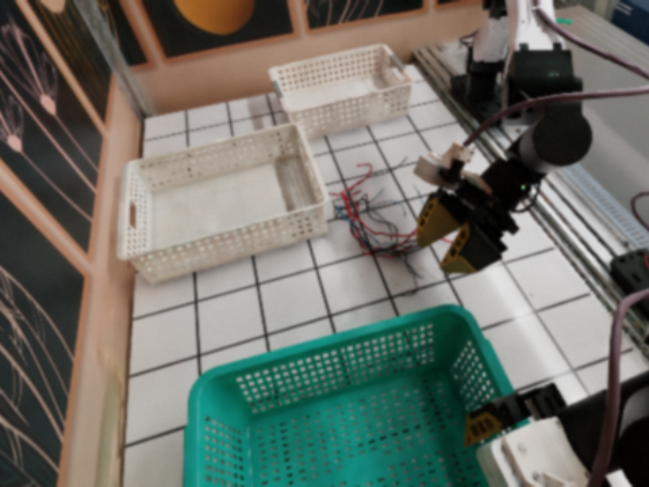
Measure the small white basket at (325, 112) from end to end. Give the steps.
Physical span ≈ 29.7 cm
Edge pixels: (282, 105), (410, 74)
Apparent span = √((410 − 282)² + (105 − 74)²) = 132 px
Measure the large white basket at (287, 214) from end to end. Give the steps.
Physical span ≈ 34.2 cm
Edge pixels: (117, 229), (319, 171)
Apparent span = √((319 − 117)² + (229 − 171)²) = 210 px
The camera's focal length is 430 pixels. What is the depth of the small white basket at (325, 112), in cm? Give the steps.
Distance = focal length × physical span ÷ apparent span = 430 × 29.7 ÷ 132 = 96.8 cm
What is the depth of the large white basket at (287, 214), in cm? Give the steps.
Distance = focal length × physical span ÷ apparent span = 430 × 34.2 ÷ 210 = 70.0 cm
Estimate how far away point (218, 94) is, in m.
1.13
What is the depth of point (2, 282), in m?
0.44
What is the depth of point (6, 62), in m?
0.57
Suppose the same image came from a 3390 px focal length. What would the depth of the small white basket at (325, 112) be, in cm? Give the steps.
Distance = focal length × physical span ÷ apparent span = 3390 × 29.7 ÷ 132 = 762.8 cm
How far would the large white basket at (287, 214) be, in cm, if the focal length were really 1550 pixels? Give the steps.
Distance = focal length × physical span ÷ apparent span = 1550 × 34.2 ÷ 210 = 252.4 cm
